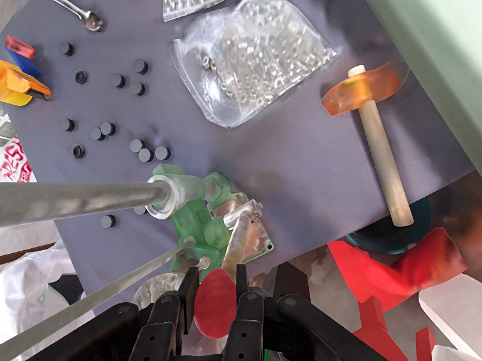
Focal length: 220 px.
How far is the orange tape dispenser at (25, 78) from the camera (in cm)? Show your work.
Actual size ≈ 16.7 cm
Edge pixels: (25, 43), (25, 104)
Size in the image = 104 - 43 = 61 px
Distance from the camera = focal length * actual size / size in the image = 220 * 16.7 / 61 = 60.2 cm
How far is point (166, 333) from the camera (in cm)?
8.2
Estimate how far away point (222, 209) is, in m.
0.492
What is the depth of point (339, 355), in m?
0.074
